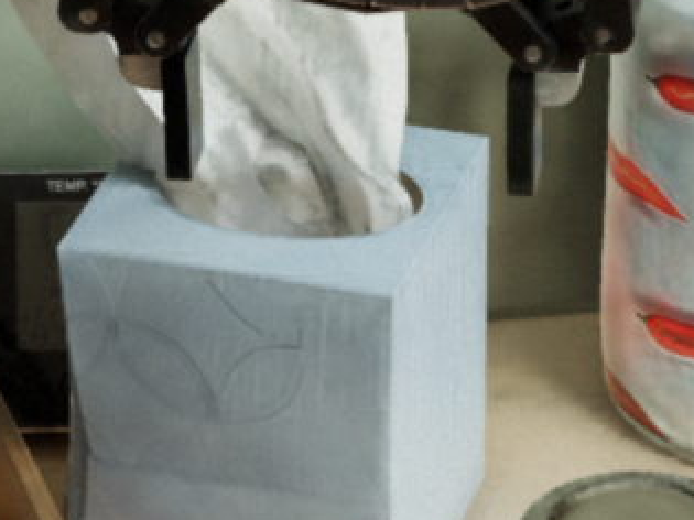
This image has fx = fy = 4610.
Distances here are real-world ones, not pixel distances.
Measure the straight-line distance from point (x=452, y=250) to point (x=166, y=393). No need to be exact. 0.1 meters
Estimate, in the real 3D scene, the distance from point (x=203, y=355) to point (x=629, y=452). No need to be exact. 0.2 meters
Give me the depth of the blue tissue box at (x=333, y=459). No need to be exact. 1.5 meters
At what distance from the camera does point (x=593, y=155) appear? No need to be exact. 1.7 meters
